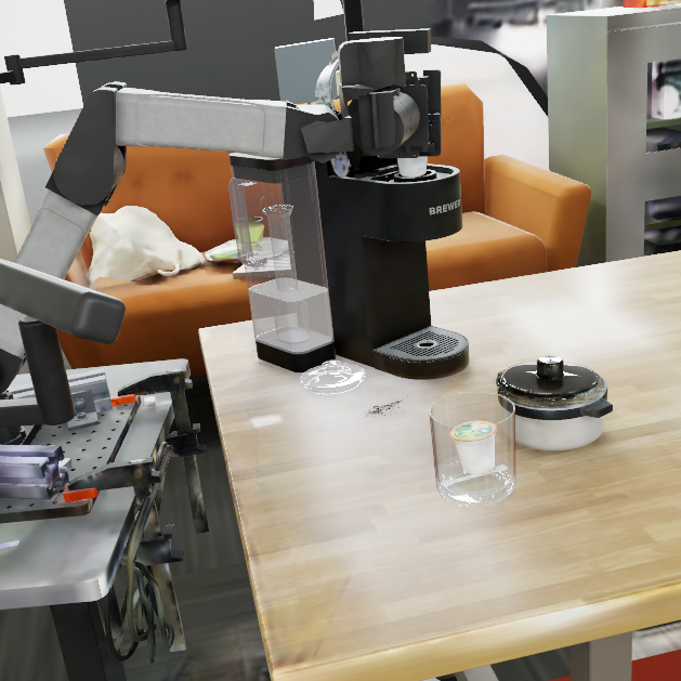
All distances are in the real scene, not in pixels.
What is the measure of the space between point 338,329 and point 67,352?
1.672 m

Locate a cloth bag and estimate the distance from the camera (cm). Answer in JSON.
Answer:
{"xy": [155, 256], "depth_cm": 309.4}

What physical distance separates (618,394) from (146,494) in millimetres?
597

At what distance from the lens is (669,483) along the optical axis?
0.984 meters

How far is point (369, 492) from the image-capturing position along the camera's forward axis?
1030 mm

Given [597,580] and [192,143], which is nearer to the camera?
[597,580]

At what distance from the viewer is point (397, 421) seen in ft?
3.898

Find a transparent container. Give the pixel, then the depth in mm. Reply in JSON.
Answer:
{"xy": [469, 468], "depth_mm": 956}

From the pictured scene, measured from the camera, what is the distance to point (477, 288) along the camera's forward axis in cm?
165.7

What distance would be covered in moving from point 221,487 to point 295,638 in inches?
71.89

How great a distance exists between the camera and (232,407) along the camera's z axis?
4.203 feet

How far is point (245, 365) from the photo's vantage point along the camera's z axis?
1.423 m

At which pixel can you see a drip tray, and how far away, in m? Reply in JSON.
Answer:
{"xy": [414, 357], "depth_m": 1.301}

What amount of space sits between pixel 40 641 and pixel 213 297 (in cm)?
117.7

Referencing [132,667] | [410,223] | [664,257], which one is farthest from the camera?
[132,667]

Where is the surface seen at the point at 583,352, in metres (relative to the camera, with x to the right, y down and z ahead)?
(0.345, 0.017, 1.339)

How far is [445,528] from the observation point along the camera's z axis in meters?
0.946

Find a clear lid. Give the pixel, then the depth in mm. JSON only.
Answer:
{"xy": [348, 378], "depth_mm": 1301}

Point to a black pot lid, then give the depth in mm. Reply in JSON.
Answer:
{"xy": [538, 387], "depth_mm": 1066}

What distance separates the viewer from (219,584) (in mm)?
2175

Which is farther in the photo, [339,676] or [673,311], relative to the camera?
[673,311]

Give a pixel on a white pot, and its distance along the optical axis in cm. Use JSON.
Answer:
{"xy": [529, 433], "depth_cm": 107.1}

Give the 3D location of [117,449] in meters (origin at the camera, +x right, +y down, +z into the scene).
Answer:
(-0.274, 0.134, 1.162)
